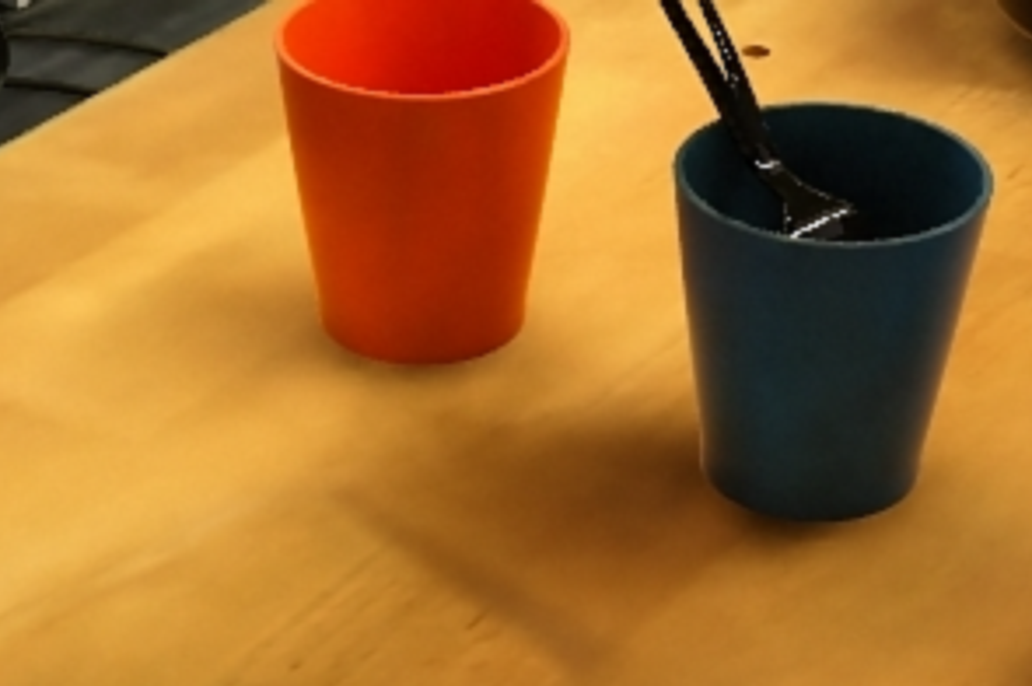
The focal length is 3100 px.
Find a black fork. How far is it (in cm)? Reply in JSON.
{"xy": [848, 225], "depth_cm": 76.3}
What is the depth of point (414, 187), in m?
0.796
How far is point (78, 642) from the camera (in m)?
0.731
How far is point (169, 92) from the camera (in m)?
0.972
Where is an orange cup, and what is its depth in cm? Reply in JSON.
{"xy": [425, 106], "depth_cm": 77.9}
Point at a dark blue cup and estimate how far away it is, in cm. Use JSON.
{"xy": [778, 330], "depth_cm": 73.7}
